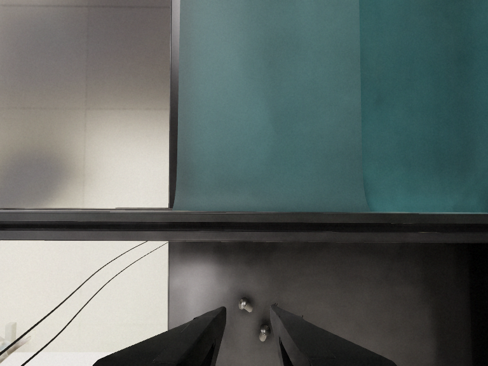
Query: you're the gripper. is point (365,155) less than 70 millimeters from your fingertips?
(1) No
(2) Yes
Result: 1
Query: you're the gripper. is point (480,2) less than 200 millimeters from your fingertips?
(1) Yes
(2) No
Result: 2
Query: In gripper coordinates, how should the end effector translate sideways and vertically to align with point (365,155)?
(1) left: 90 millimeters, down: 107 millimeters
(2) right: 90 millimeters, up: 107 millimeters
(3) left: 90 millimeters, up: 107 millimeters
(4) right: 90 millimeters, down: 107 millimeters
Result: 2
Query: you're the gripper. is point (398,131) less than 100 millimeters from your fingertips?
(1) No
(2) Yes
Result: 1
